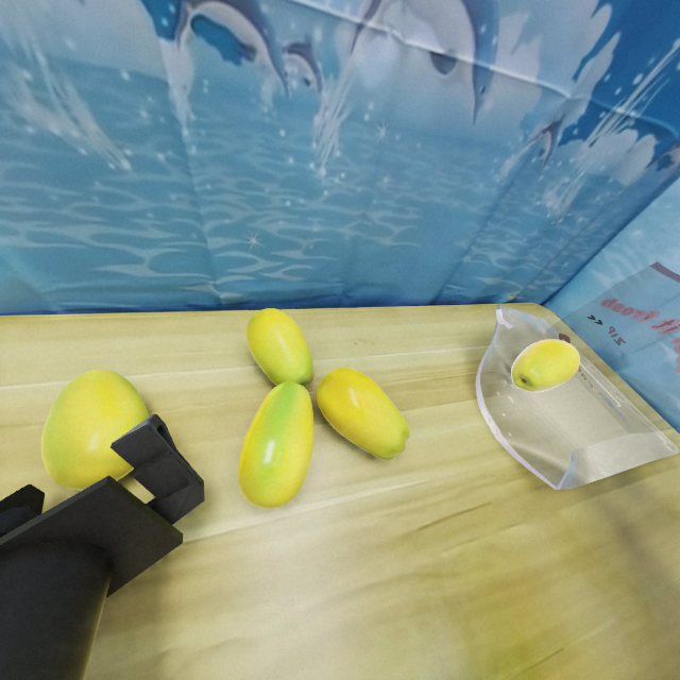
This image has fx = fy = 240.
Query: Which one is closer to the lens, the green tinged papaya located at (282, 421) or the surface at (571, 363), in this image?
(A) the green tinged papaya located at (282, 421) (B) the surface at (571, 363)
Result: A
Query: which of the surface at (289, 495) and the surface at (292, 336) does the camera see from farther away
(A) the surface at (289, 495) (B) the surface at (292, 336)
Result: B
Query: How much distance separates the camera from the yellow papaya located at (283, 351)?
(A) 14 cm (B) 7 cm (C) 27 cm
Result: C
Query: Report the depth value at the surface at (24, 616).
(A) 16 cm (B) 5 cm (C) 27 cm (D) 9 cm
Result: D
